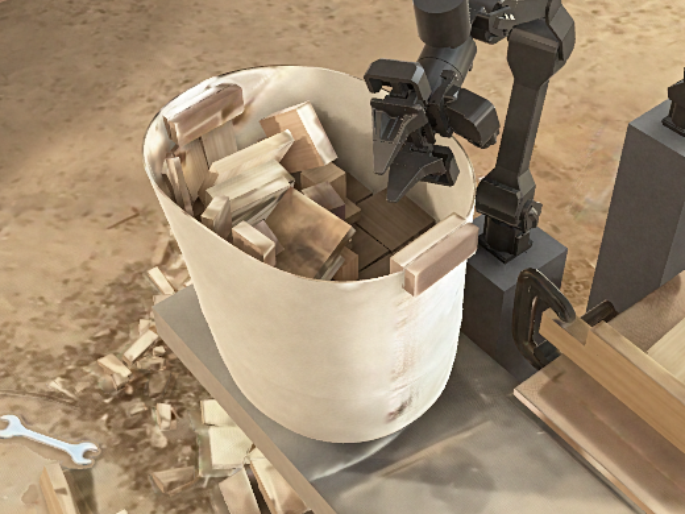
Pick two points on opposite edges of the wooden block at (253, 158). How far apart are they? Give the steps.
Real size: about 14.0 cm
Endpoints: (200, 186), (292, 138)
Apparent size = sqrt((292 - 200)^2 + (186 - 138)^2) = 104 px
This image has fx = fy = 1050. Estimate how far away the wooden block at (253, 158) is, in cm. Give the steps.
Depth = focal length * real size / apparent size = 1050 * 14.0 / 104 = 141.3 cm
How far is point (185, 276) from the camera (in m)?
2.782
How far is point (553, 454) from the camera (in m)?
1.382
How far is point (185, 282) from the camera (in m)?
2.763
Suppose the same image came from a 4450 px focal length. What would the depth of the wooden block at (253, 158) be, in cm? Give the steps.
Depth = focal length * real size / apparent size = 4450 * 14.0 / 104 = 599.0 cm
